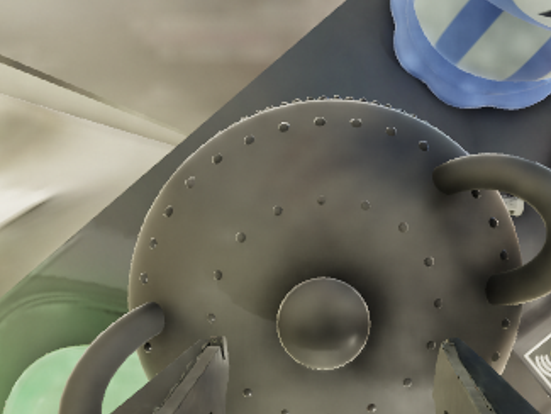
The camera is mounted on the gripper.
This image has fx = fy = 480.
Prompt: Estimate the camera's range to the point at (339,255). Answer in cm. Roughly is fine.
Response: 12 centimeters

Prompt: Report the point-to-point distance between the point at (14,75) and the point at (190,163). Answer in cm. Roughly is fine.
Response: 50 centimeters

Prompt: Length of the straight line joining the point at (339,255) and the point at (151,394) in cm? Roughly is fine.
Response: 6 centimeters

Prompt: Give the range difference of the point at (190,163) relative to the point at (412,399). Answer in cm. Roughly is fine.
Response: 2 centimeters

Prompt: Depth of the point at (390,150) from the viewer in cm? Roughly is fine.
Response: 13 centimeters

